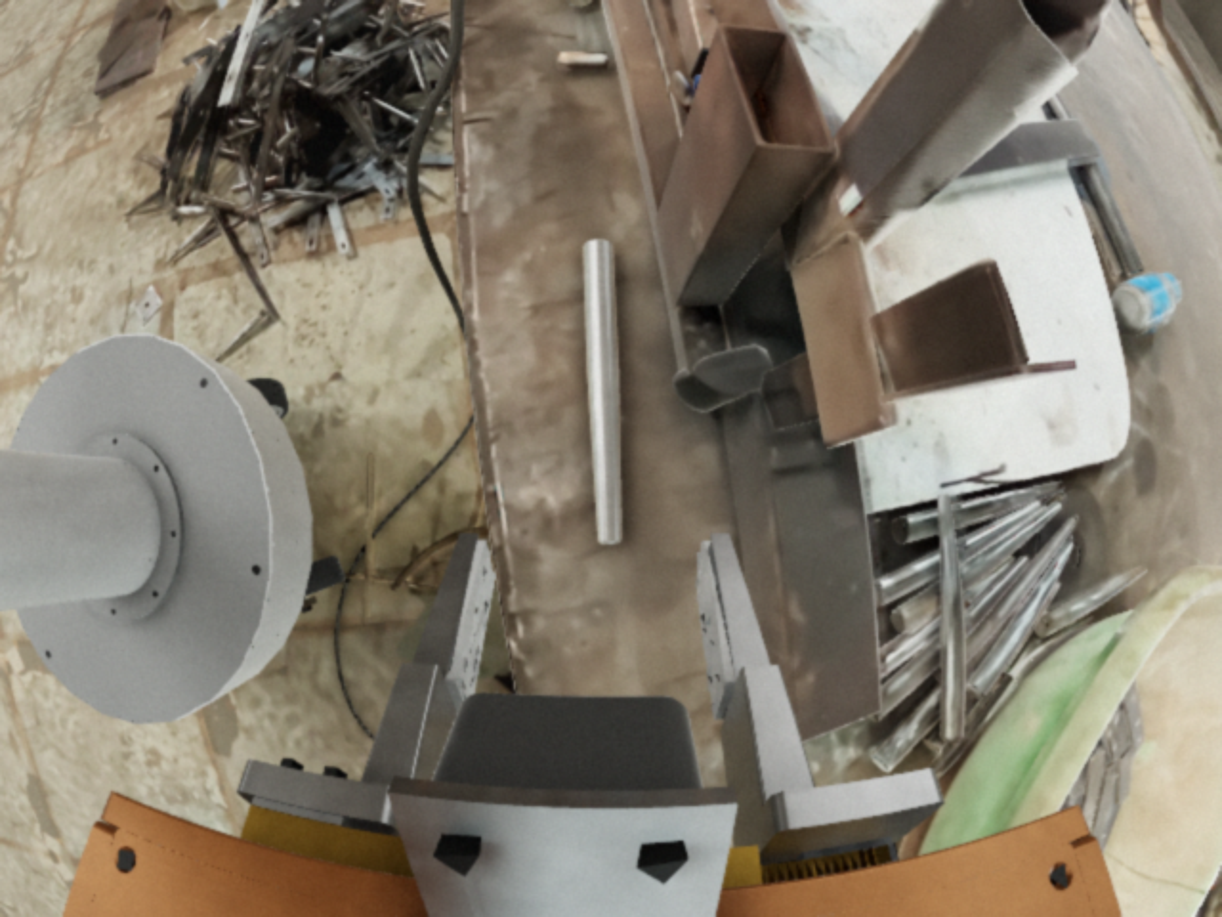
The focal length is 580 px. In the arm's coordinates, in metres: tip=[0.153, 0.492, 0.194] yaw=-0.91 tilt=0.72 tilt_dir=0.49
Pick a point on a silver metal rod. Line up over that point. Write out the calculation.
Silver metal rod: at (600, 323)
Going straight down, the gripper lands at: (559, 534)
Gap right in the image: about 0.018 m
Gap up in the image: about 0.100 m
Image right, in the arm's axes = (cos(yaw), sin(yaw)) = (cos(-0.91), sin(-0.91)) = (0.614, -0.790)
Image up, in the arm's axes = (-sin(yaw), cos(yaw)) = (0.790, 0.614)
Move = gap right * image right + gap up * image up = 0.018 * (0.614, -0.790) + 0.100 * (0.790, 0.614) = (0.090, 0.047) m
Target = tip + move = (0.153, 0.492) + (0.090, 0.047) = (0.243, 0.539) m
Length of the move = sqrt(0.090^2 + 0.047^2) = 0.102 m
Lined up to begin with (within 0.02 m)? 0.102 >= 0.02, so no
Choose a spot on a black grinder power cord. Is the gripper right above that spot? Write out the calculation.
Black grinder power cord: at (449, 71)
Going straight down, the gripper lands at: (559, 534)
Gap right in the image: about -0.072 m
Gap up in the image: about 0.264 m
Image right, in the arm's axes = (cos(yaw), sin(yaw)) = (cos(-0.91), sin(-0.91)) = (0.614, -0.790)
Image up, in the arm's axes = (-sin(yaw), cos(yaw)) = (0.790, 0.614)
Move = gap right * image right + gap up * image up = -0.072 * (0.614, -0.790) + 0.264 * (0.790, 0.614) = (0.164, 0.219) m
Target = tip + move = (0.153, 0.492) + (0.164, 0.219) = (0.317, 0.711) m
Length of the move = sqrt(0.164^2 + 0.219^2) = 0.274 m
Lined up (within 0.02 m)? 0.274 >= 0.02, so no
